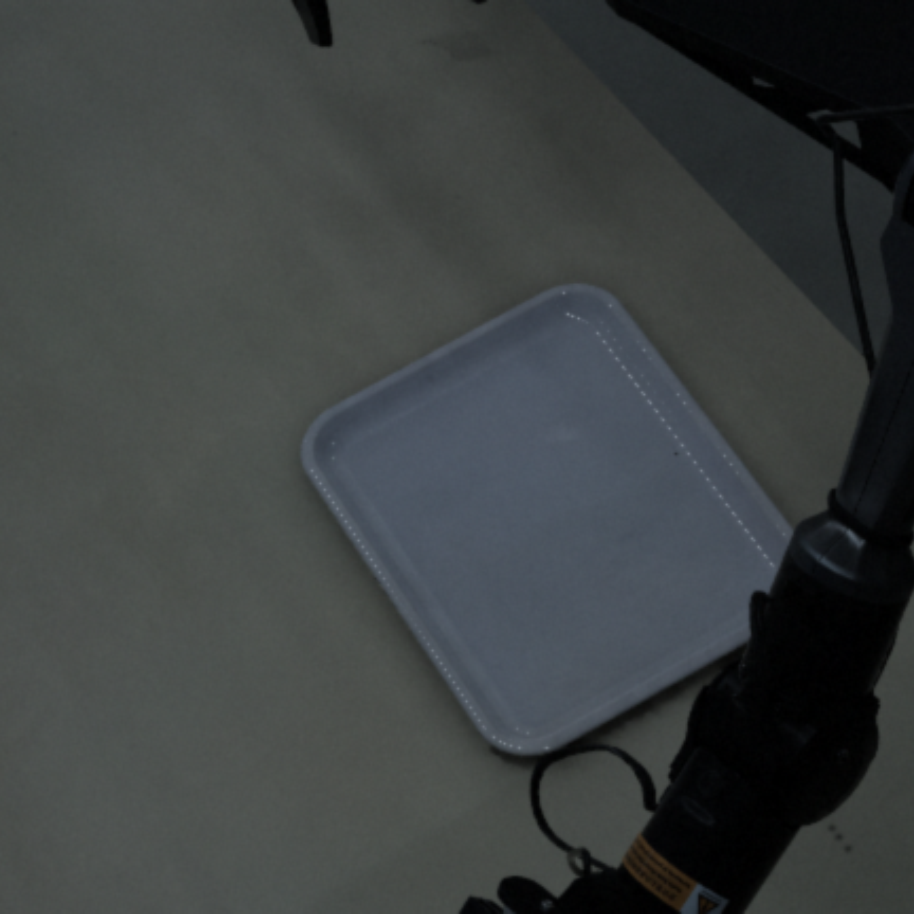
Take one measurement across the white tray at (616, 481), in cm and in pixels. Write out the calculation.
Actual span ≈ 19.6 cm
Edge pixels: (402, 616), (704, 414)
Span in pixels = √((704 - 402)² + (616 - 414)²) = 363 px
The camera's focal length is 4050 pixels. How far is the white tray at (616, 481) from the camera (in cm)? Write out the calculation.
Depth = focal length · actual span / span in pixels = 4050 · 19.6 / 363 = 218.7 cm
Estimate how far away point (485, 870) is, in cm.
203.3
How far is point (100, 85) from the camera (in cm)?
238.5
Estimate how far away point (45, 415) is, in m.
2.247
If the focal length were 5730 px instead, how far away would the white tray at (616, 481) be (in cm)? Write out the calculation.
Depth = focal length · actual span / span in pixels = 5730 · 19.6 / 363 = 309.4 cm
